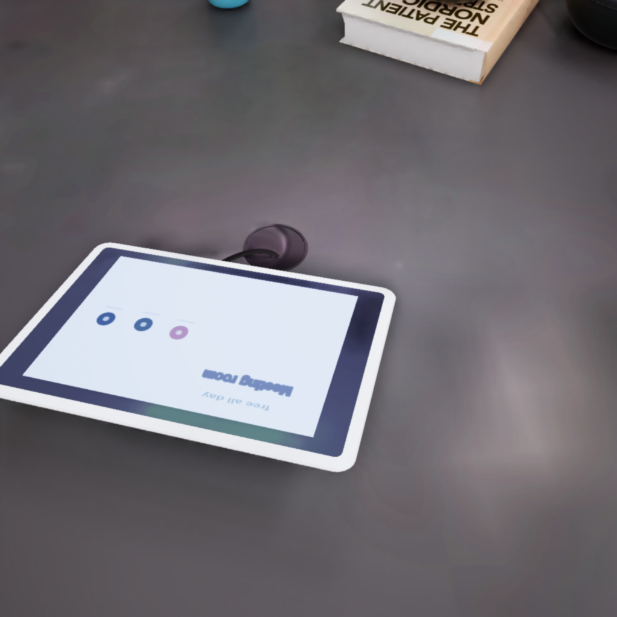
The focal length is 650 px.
Need the camera-distance difference: pixel (25,275) minus the white-framed tablet at (120,326).
1. 3.3 inches 2. 1.7 inches
Answer: 1
Depth to pixel (518,159), please.
1. 12.9 inches 2. 26.1 inches
Answer: 2
As seen in the photo, which lies farther from the camera: pixel (54,182) or pixel (203,48)?
1. pixel (54,182) 2. pixel (203,48)
Answer: 2
Estimate, in the real 3D scene, the distance from pixel (518,159) to the white-framed tablet at (120,326).
1. 16.8 inches 2. 31.2 inches
Answer: 1
